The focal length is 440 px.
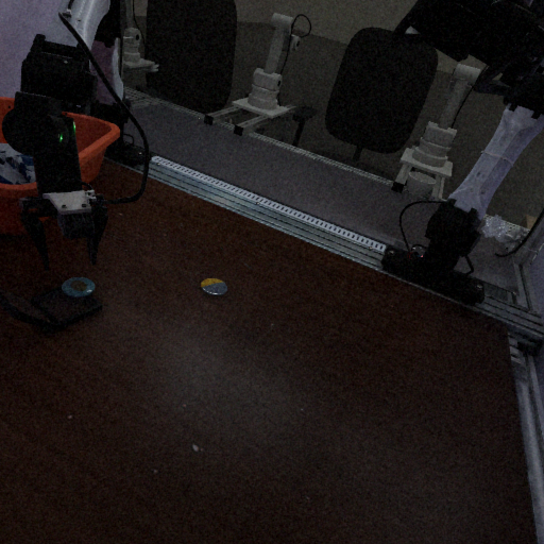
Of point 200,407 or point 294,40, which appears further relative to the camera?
point 294,40

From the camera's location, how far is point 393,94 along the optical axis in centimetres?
216.5

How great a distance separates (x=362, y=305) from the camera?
2.522 ft

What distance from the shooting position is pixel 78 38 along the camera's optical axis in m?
0.518

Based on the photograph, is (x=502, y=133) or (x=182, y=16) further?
(x=182, y=16)

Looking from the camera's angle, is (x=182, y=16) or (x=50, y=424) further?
(x=182, y=16)

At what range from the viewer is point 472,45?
18.47 inches

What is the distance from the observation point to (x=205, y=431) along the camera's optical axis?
49.2cm

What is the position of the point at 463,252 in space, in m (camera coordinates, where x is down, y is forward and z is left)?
(-0.039, 0.812, -0.351)

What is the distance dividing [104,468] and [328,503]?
0.752 ft

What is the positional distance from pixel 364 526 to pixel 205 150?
1003 mm

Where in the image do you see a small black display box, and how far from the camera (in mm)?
[66,313], 570 mm

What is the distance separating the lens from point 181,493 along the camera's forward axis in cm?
43.1

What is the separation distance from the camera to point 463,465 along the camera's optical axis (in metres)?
0.542

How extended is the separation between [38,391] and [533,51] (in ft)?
2.003

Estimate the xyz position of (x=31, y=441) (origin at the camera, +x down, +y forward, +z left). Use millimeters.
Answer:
(168, 434, 241)

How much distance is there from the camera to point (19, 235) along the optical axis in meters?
0.696

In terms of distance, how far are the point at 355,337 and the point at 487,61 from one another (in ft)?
1.347
